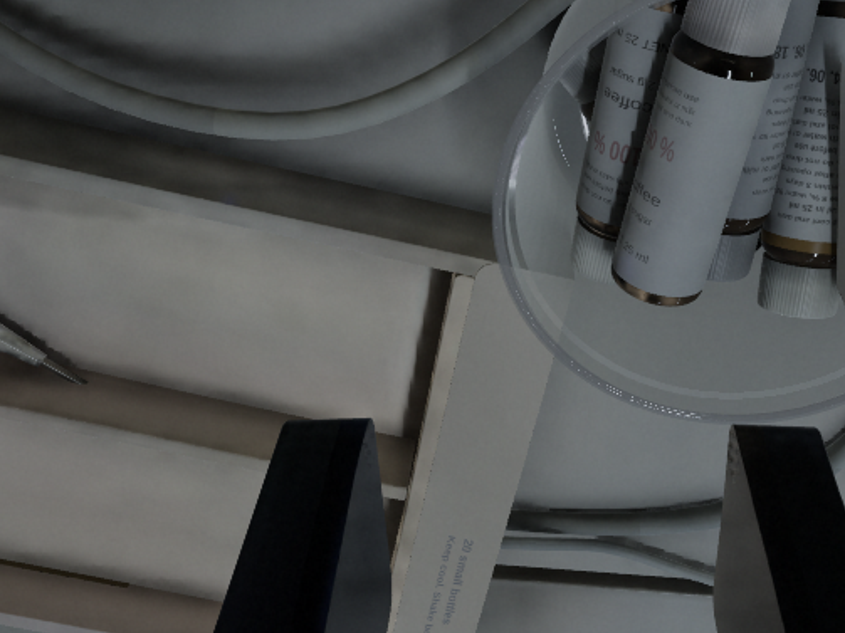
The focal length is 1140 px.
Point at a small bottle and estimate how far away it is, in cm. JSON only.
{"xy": [687, 182], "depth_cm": 25.8}
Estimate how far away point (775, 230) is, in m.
0.289
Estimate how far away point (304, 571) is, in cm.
7.8
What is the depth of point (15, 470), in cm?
39.7
